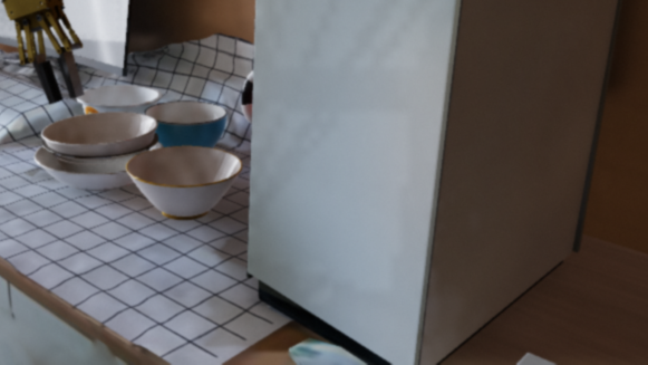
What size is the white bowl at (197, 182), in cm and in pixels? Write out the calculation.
Actual span: about 12.6 cm
Opposite edges: (134, 183), (232, 183)
Span in pixels = 232 - 134 = 98 px
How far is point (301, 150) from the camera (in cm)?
66.6
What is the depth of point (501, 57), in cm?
59.8
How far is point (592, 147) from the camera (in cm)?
83.5
